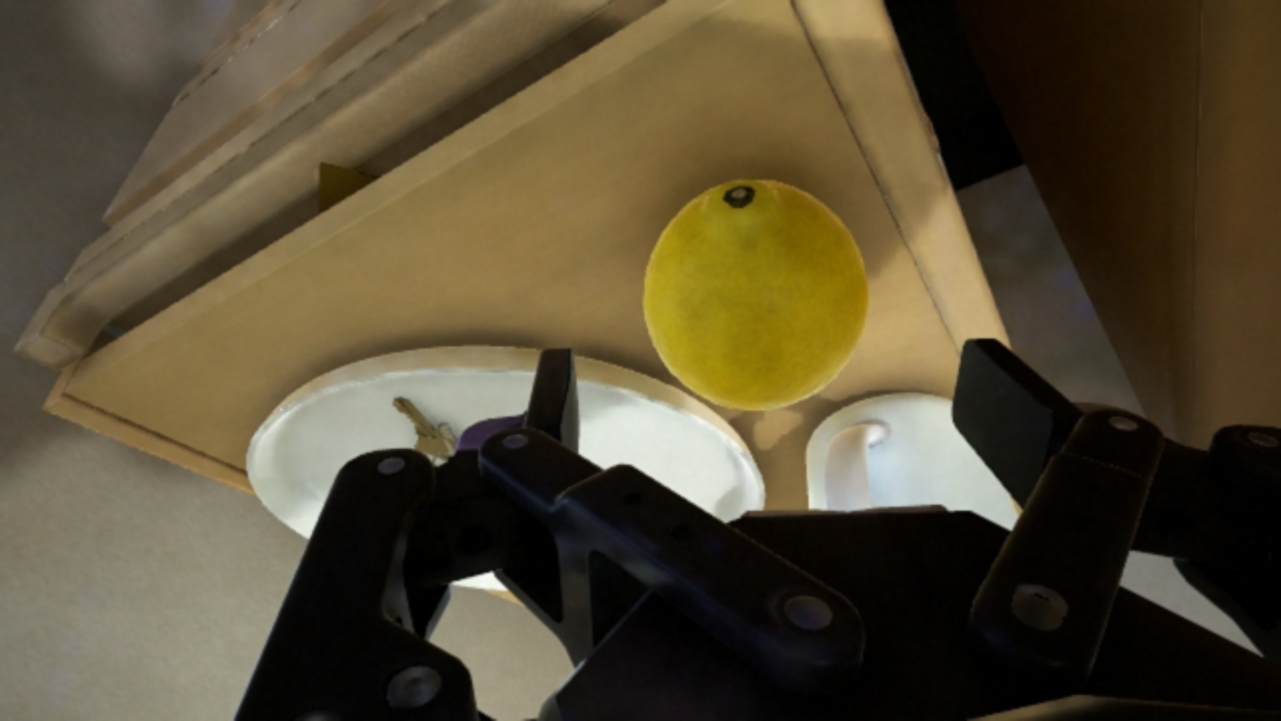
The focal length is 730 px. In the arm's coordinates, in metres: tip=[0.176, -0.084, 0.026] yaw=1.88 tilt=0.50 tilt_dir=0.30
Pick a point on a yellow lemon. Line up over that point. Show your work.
Yellow lemon: at (741, 297)
Where the gripper would land: (746, 267)
Offset right in the image ≈ -0.001 m
Offset up in the image ≈ -0.005 m
Image right, in the arm's axes = (cos(yaw), sin(yaw)) = (cos(1.88), sin(1.88)) = (-0.304, 0.953)
Image up, in the arm's axes = (-sin(yaw), cos(yaw)) = (-0.953, -0.304)
Move = offset right × image right + offset up × image up = -0.001 × (-0.304, 0.953) + (-0.005) × (-0.953, -0.304) = (0.005, 0.001) m
New position = tip + move = (0.176, -0.084) + (0.005, 0.001) = (0.181, -0.083) m
Length of the move = √(0.005² + 0.001²) = 0.005 m
Already lined up (within 0.02 m)? 0.005 < 0.02, so yes
